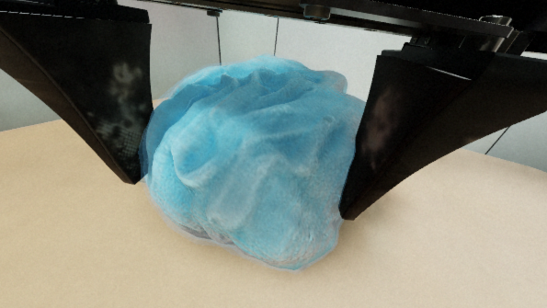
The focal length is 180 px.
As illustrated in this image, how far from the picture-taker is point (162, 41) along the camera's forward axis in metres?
0.317

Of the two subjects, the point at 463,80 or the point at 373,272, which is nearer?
the point at 463,80

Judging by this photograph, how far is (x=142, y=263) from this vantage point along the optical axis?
0.105 meters

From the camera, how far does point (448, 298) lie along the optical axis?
0.355 ft

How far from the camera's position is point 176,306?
0.091m

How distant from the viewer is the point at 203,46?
39.6cm

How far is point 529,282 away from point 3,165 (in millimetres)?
405

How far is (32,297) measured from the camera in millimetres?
88

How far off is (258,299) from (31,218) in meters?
0.154

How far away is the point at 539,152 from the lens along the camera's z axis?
283 millimetres

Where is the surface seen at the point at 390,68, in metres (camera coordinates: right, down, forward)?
(0.043, -0.031, 0.068)

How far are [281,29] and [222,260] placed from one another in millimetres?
401

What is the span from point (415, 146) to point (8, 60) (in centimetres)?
11.7

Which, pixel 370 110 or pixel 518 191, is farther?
pixel 518 191

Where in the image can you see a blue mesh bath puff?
[235, 166]

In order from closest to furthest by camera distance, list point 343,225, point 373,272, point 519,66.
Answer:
point 519,66 → point 373,272 → point 343,225

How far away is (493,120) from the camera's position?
4.3 cm

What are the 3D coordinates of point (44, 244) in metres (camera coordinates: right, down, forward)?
(-0.133, 0.052, 0.108)
